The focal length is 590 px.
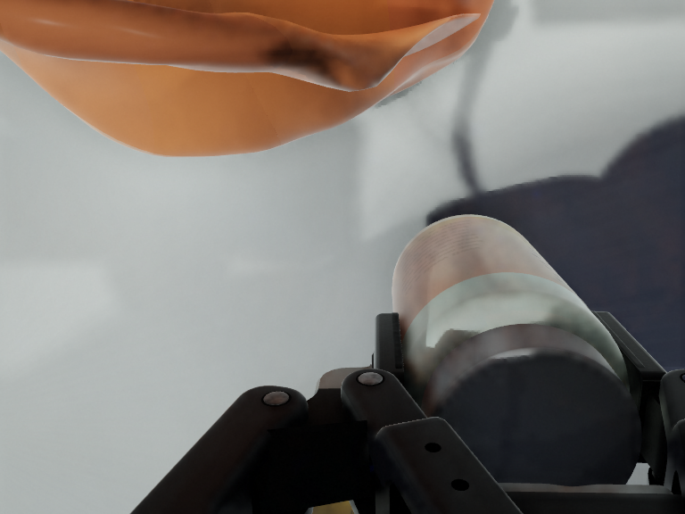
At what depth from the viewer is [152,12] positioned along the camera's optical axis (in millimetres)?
74

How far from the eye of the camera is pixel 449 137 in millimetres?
215

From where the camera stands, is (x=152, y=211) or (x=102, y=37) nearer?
(x=102, y=37)

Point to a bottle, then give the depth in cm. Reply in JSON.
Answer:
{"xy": [457, 298], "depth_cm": 13.2}

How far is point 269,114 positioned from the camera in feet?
0.509

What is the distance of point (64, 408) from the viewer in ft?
0.848

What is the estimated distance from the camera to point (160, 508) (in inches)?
3.36

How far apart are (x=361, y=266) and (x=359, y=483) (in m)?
0.135

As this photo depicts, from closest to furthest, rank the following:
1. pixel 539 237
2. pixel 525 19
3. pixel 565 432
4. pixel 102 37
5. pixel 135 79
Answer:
1. pixel 102 37
2. pixel 565 432
3. pixel 135 79
4. pixel 525 19
5. pixel 539 237

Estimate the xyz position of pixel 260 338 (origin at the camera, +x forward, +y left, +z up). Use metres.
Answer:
(0.243, 0.034, -0.034)

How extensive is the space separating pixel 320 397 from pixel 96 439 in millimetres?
181

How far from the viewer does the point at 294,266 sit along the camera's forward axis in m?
0.233

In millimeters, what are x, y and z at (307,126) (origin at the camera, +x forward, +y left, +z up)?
(166, 10, 37)

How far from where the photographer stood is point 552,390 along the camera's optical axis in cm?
11.2

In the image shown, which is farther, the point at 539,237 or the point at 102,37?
the point at 539,237

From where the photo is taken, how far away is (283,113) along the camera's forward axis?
15.6 centimetres

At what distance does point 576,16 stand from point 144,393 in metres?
0.223

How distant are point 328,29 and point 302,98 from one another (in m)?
0.023
